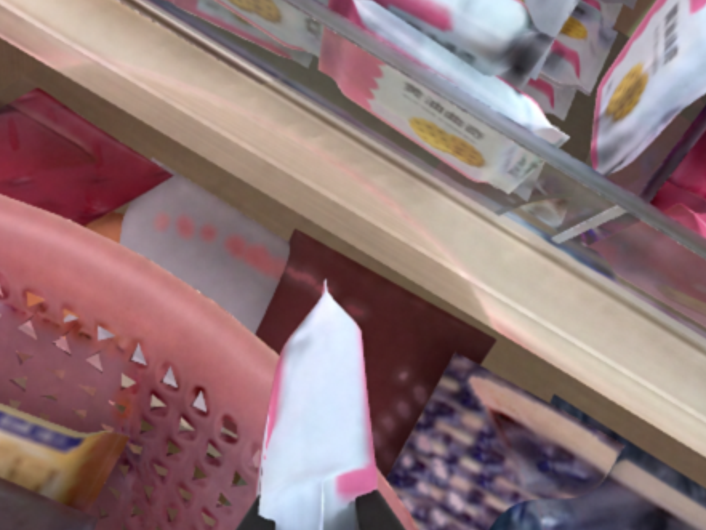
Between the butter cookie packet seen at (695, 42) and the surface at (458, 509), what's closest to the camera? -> Between the butter cookie packet seen at (695, 42) and the surface at (458, 509), the one that comes first in depth is the butter cookie packet seen at (695, 42).
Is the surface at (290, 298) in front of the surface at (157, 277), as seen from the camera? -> no
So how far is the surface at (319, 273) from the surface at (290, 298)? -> Taking depth into account, the surface at (319, 273) and the surface at (290, 298) are 1.0 inches apart.
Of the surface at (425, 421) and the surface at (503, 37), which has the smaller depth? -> Weighing the surface at (425, 421) against the surface at (503, 37) for camera distance, the nearer is the surface at (503, 37).
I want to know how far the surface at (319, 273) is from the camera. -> The surface at (319, 273) is at a depth of 17.1 inches.
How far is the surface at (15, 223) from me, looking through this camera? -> Seen from the camera, the surface at (15, 223) lies at a depth of 8.6 inches.
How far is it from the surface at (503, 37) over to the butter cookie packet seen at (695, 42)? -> The distance separating the surface at (503, 37) and the butter cookie packet seen at (695, 42) is roughly 2.1 inches.
